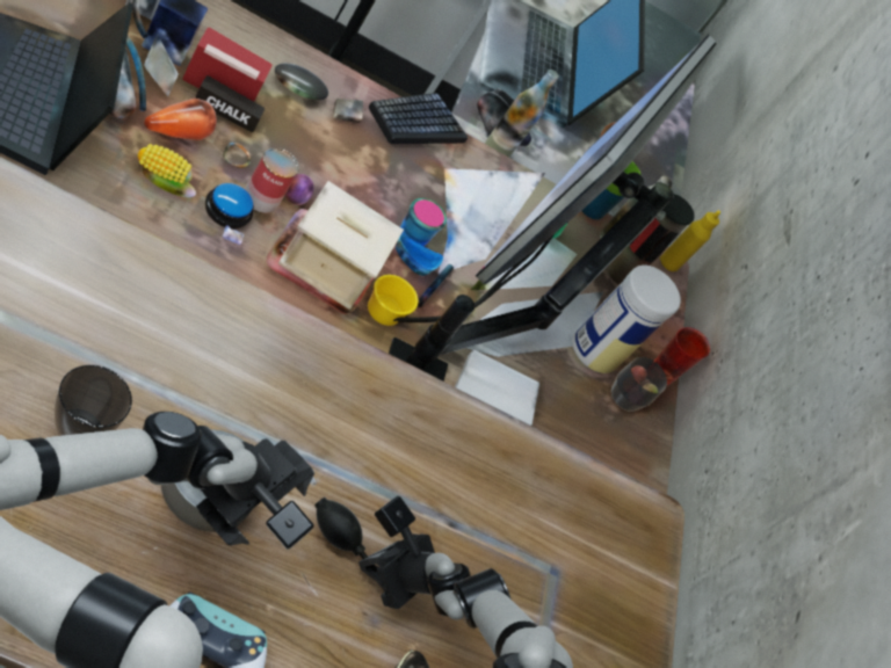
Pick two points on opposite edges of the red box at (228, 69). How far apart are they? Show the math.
Actual size ≈ 13.6 cm
Edge pixels: (193, 52), (262, 86)
Size in pixels = √((262 - 193)² + (86 - 52)²) = 77 px
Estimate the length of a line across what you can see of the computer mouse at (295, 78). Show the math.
Actual size ≈ 11.4 cm
Edge pixels: (274, 68), (328, 95)
Size in pixels = √((328 - 274)² + (95 - 68)²) = 60 px
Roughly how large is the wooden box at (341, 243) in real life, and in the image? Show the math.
Actual size ≈ 16.2 cm
Edge pixels: (314, 286), (366, 206)
Size in pixels = √((366 - 314)² + (286 - 206)²) = 95 px
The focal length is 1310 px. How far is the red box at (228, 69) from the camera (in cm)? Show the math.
Distance from the camera = focal length · actual size / size in pixels = 1310 · 13.6 / 77 = 231.4 cm
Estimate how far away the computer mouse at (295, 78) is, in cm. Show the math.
Distance from the camera = focal length · actual size / size in pixels = 1310 · 11.4 / 60 = 248.9 cm
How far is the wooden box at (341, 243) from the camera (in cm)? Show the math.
Distance from the camera = focal length · actual size / size in pixels = 1310 · 16.2 / 95 = 223.4 cm
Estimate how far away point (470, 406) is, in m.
2.20
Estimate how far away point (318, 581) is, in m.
1.87
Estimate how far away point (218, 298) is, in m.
2.08
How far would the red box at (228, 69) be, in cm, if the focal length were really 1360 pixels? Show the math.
Distance from the camera = focal length · actual size / size in pixels = 1360 · 13.6 / 77 = 240.2 cm
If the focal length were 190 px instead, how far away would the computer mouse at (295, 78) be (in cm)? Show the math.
Distance from the camera = focal length · actual size / size in pixels = 190 · 11.4 / 60 = 36.1 cm
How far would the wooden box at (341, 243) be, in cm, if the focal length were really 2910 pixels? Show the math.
Distance from the camera = focal length · actual size / size in pixels = 2910 · 16.2 / 95 = 496.2 cm
